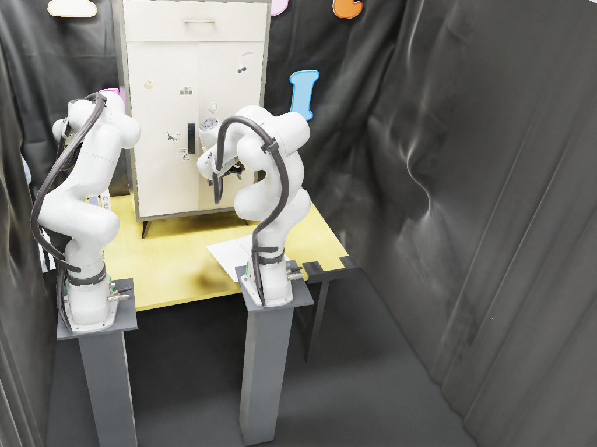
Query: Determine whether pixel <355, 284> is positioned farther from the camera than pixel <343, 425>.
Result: yes
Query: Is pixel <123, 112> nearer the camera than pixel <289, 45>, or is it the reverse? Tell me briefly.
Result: Pixel <123, 112>, it seems.
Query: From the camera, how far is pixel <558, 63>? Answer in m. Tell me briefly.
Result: Roughly 1.87 m.
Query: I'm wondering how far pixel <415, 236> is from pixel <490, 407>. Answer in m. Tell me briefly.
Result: Looks like 0.96 m.
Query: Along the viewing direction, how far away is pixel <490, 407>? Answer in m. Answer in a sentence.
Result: That's 2.46 m.
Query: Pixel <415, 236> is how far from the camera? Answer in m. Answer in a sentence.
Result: It's 2.94 m away.
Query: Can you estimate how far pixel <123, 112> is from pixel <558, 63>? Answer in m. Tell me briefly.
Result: approx 1.52 m
